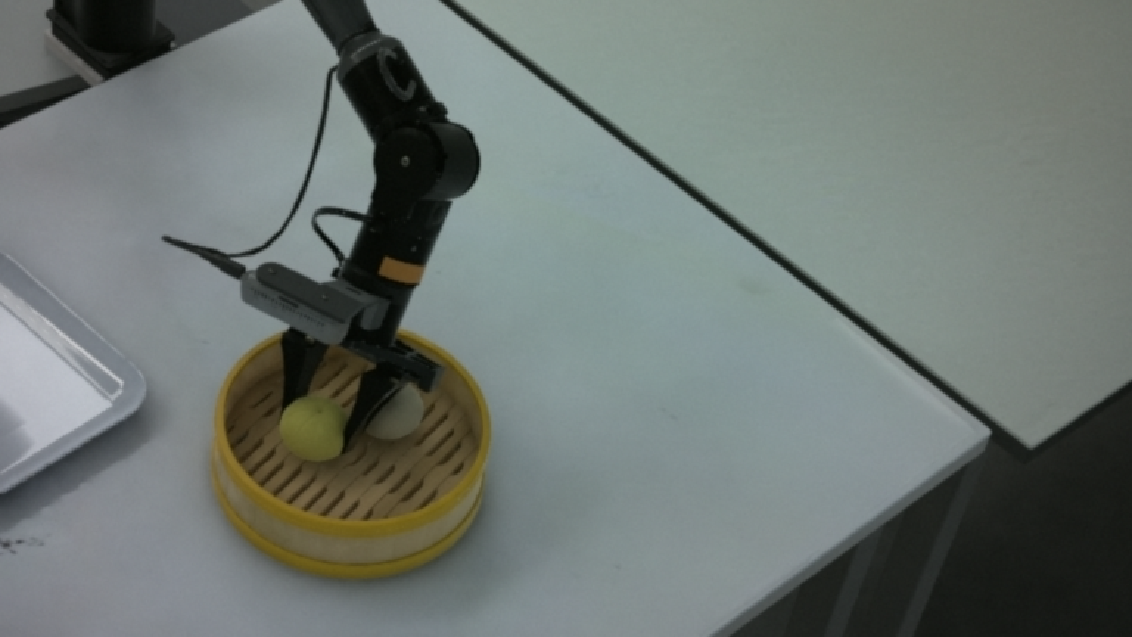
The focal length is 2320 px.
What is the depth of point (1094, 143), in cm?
224.1
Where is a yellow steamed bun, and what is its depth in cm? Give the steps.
Pixel: (319, 440)
Opposite edges: (280, 420), (343, 433)
Apparent span = √((343 - 280)² + (433 - 420)²) = 64 px
True span ≈ 5.0 cm
Depth = focal length · true span / apparent span = 2320 · 5.0 / 64 = 181.2 cm
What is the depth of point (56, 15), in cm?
212.6
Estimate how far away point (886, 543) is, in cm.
282.8
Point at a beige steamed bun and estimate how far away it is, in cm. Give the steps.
Pixel: (403, 404)
Opposite edges: (379, 437), (419, 397)
Apparent span = √((419 - 379)² + (437 - 397)²) = 57 px
True span ≈ 4.4 cm
Depth = focal length · true span / apparent span = 2320 · 4.4 / 57 = 179.1 cm
